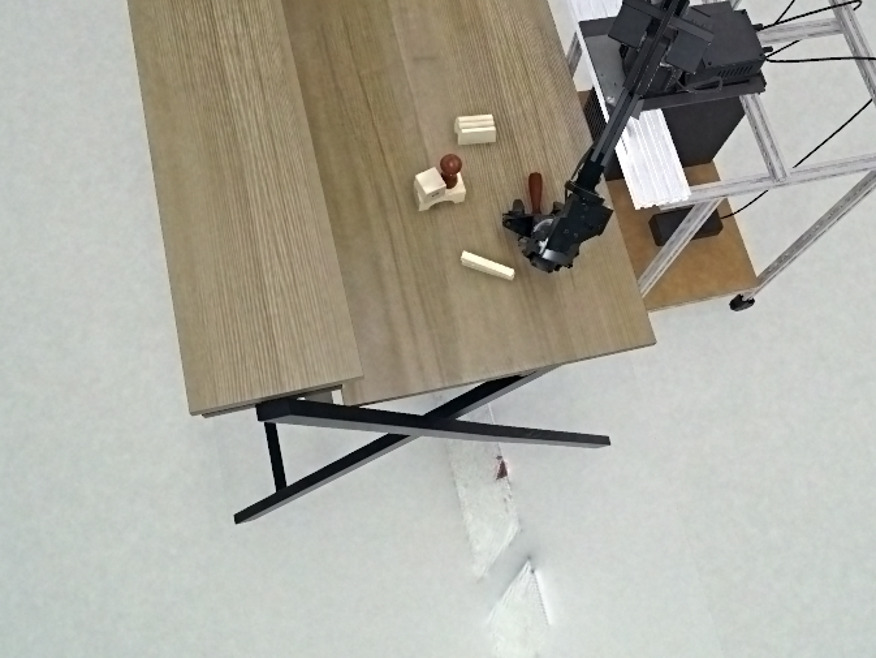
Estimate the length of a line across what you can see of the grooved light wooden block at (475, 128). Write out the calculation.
Real size ≈ 5.8 cm
Edge pixels: (454, 131), (495, 127)
Size in the image = sqrt((495 - 454)^2 + (131 - 127)^2) = 41 px
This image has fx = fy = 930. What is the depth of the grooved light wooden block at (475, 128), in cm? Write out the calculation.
Distance from the camera = focal length * real size / size in the image = 930 * 5.8 / 41 = 131.6 cm
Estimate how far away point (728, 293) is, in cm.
186.4
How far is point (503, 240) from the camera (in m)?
1.220
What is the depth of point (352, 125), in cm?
125.1
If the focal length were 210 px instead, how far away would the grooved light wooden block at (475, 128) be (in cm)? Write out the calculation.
Distance from the camera = focal length * real size / size in the image = 210 * 5.8 / 41 = 29.7 cm
